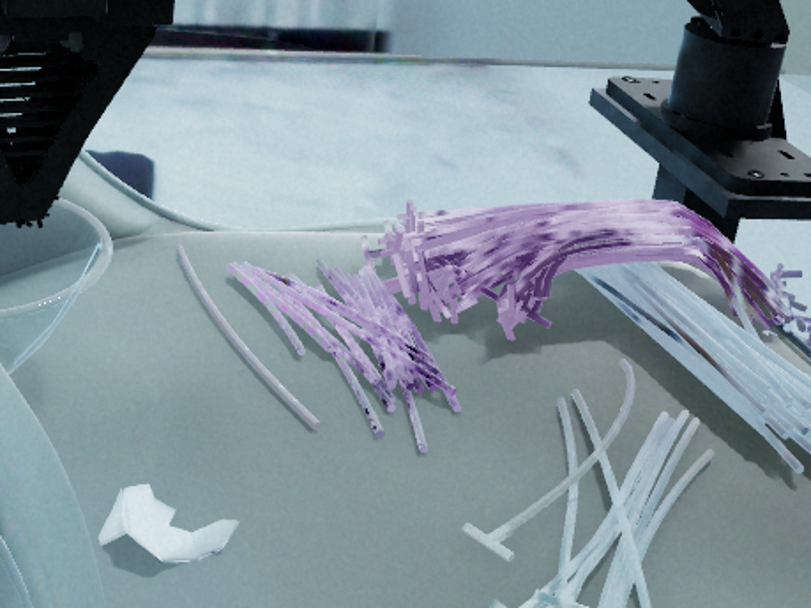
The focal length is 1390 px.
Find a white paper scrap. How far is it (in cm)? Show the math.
Pixel: (135, 516)
Opposite edges: (113, 510), (215, 551)
Apparent size = √((215 − 113)² + (551 − 510)²) = 110 px
True size ≈ 3.4 cm
Distance from the camera = focal length × true size ÷ apparent size = 1390 × 3.4 ÷ 110 = 43.0 cm
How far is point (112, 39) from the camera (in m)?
0.378
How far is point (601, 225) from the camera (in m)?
0.592
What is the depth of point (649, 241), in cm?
57.6
